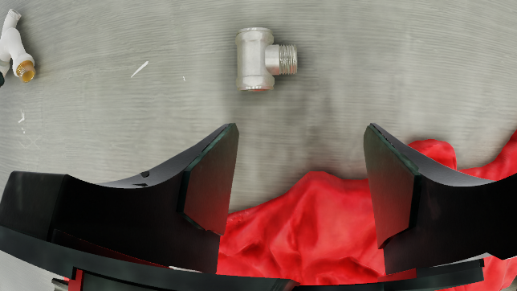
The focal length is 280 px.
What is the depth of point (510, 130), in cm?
20.0
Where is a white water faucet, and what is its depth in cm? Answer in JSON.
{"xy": [5, 52], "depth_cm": 18.3}
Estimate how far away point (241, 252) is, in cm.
19.9
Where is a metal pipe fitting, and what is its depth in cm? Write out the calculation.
Position in the image: (260, 70)
Edges: (237, 59), (296, 58)
Size in the image = √((296 − 237)² + (59 − 58)²) = 59 px
Real size ≈ 4.0 cm
Distance = focal length × real size ÷ size in the image = 280 × 4.0 ÷ 59 = 19.0 cm
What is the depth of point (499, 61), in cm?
19.1
